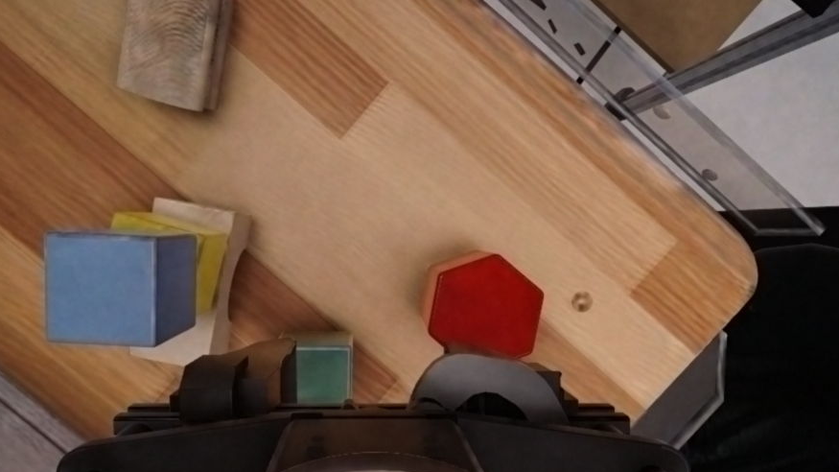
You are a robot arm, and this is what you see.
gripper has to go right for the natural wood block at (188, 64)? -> no
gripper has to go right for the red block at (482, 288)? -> yes
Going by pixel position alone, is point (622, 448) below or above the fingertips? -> In the image, point (622, 448) is below the fingertips.
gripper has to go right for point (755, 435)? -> yes
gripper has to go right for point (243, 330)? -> no
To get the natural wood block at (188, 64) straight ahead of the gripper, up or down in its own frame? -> It's up in the gripper's frame.
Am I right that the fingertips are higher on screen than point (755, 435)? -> Yes.
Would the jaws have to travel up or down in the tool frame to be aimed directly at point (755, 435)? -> Move the gripper down.
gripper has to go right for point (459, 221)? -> yes
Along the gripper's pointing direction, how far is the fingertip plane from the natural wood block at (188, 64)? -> Close to 5 centimetres.
